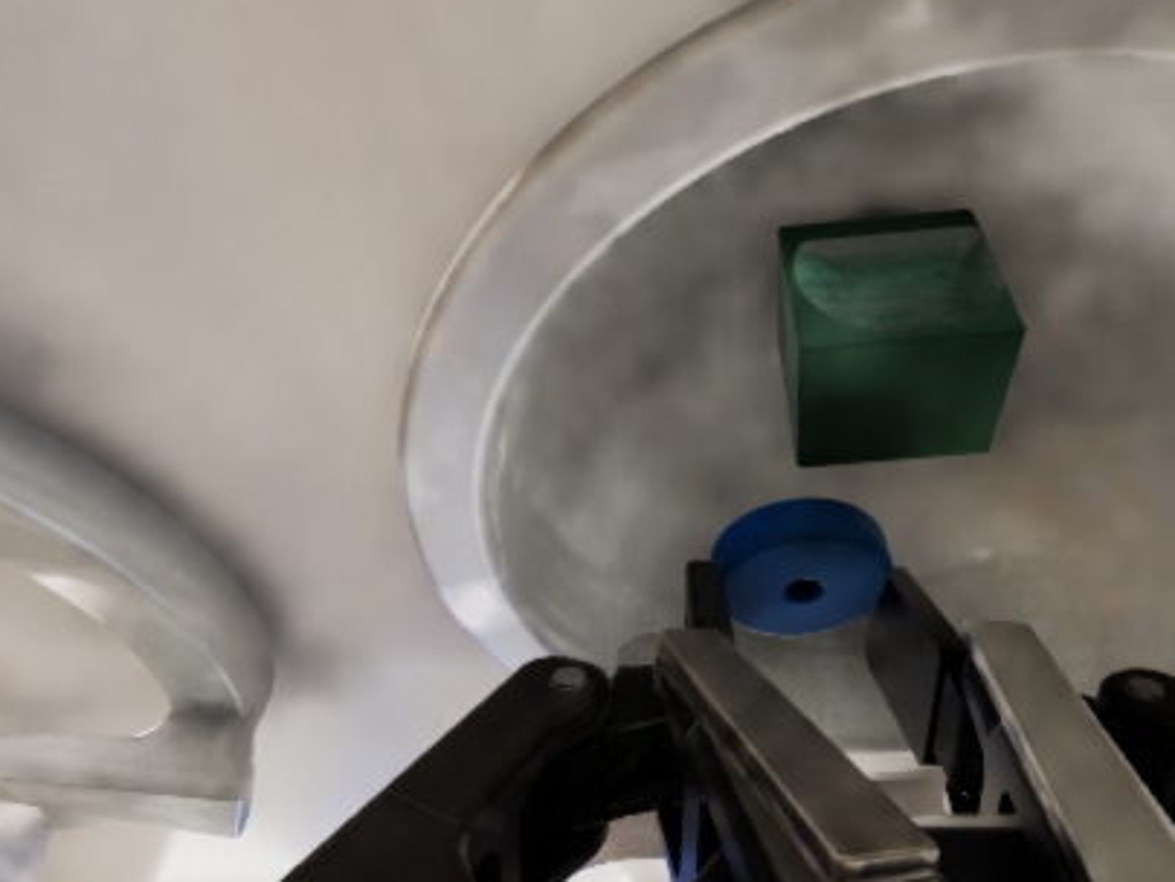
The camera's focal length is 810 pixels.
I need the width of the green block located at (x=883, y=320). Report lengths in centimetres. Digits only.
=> 4.7
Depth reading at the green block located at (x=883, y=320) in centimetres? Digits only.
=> 13.5
